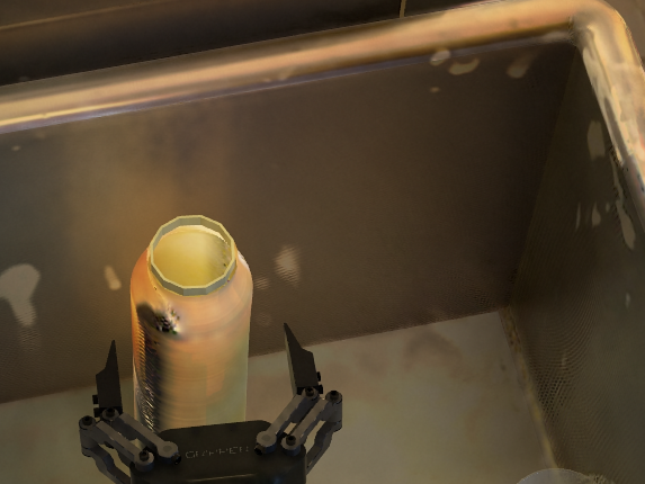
The distance between the camera and the large bottle near (x=207, y=385) comes out to 1.24 m.
Seen from the camera, the point at (x=614, y=240) lies at a depth of 1.22 m.
Along the camera's viewing axis, the point at (x=446, y=188) is 1.33 m out.
The estimated depth of the point at (x=280, y=351) from the camera is 1.46 m.
Seen from the camera, the point at (x=462, y=248) lies at a depth of 1.40 m.
